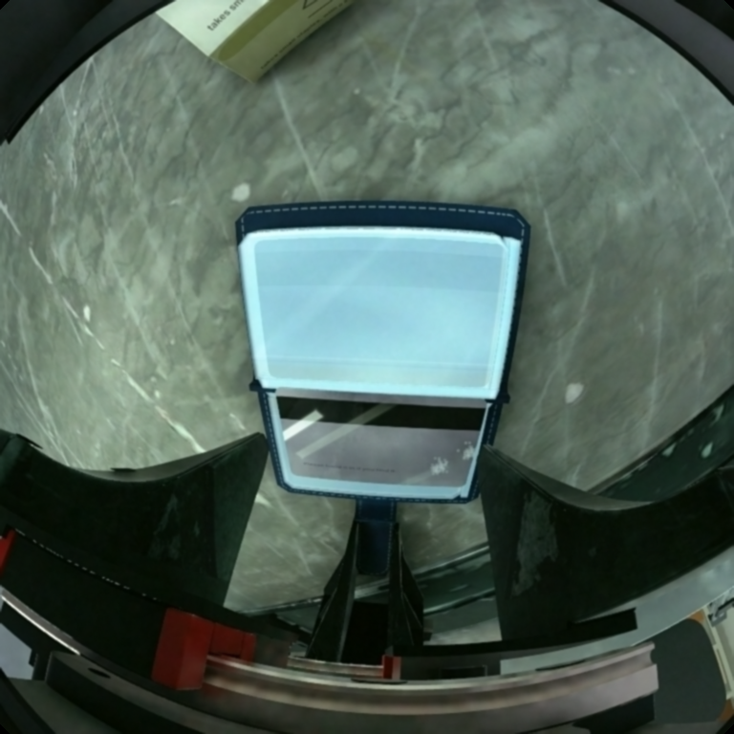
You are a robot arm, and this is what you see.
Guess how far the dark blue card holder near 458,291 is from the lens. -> About 11.1 cm from the camera.
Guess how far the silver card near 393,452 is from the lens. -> About 15.2 cm from the camera.
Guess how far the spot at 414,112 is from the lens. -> About 9.7 cm from the camera.
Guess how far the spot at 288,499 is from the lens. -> About 18.8 cm from the camera.
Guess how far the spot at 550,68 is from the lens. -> About 8.1 cm from the camera.
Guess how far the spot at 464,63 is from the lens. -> About 8.6 cm from the camera.
